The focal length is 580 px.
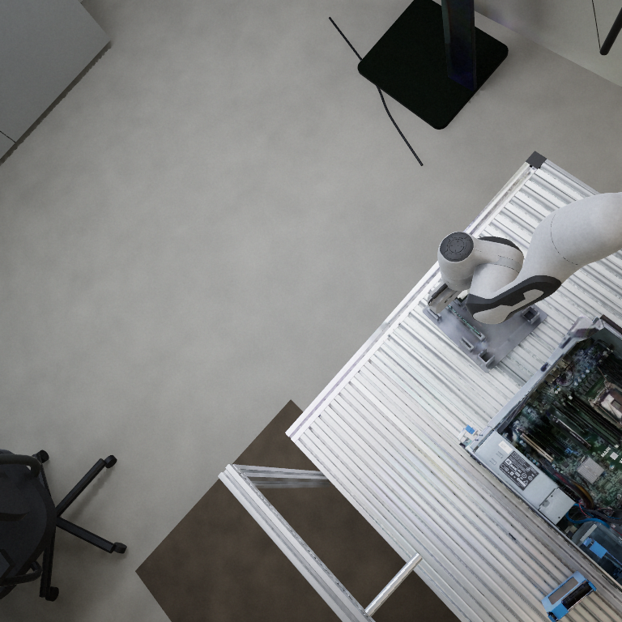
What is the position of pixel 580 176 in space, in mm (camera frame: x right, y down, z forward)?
(1101, -548, 2377)

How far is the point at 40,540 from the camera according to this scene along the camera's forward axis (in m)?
2.074

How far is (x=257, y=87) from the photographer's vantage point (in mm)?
2970

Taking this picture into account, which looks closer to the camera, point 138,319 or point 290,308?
point 290,308

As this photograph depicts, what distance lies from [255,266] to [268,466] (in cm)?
89.8

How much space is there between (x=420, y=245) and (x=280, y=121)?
3.225 feet

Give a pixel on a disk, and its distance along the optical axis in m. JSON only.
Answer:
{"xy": [565, 603], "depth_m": 1.167}

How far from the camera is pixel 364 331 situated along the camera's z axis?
2.452m

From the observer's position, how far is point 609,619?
126.0 cm

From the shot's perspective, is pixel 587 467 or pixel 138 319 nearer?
pixel 587 467

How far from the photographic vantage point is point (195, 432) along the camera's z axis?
253.9 cm

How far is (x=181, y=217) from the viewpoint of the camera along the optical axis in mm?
2878

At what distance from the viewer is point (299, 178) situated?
2750 mm

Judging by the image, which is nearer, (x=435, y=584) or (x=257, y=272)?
(x=435, y=584)

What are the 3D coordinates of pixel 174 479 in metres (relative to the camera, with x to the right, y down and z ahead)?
(-0.588, 0.728, 2.506)

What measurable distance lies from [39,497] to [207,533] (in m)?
0.672

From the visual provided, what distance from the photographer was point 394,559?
2.170 m

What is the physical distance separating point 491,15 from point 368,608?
2.649m
